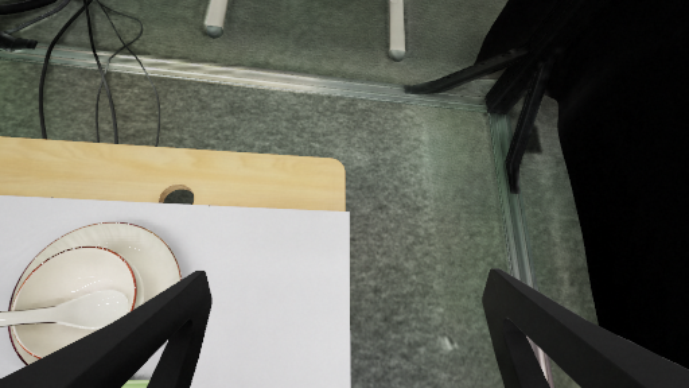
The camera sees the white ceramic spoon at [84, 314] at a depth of 0.40m.
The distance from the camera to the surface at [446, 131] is 1.37m.
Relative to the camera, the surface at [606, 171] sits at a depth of 1.05m.
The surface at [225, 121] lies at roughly 1.25m from the camera.
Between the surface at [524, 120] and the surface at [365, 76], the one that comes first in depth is the surface at [524, 120].
